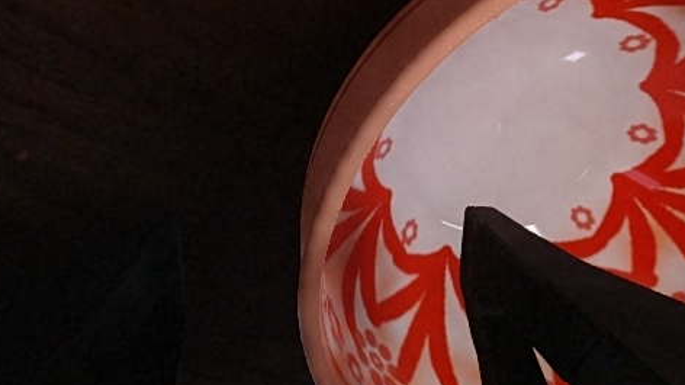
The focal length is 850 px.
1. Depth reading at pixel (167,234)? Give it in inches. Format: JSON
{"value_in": 5.2}
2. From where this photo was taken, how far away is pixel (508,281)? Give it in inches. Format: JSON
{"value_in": 4.5}
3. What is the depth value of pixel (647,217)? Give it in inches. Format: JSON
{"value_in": 7.6}
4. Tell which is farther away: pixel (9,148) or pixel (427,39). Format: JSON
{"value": "pixel (9,148)"}
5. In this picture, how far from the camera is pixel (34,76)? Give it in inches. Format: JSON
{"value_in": 6.3}
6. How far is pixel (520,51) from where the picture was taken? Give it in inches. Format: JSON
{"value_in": 6.9}
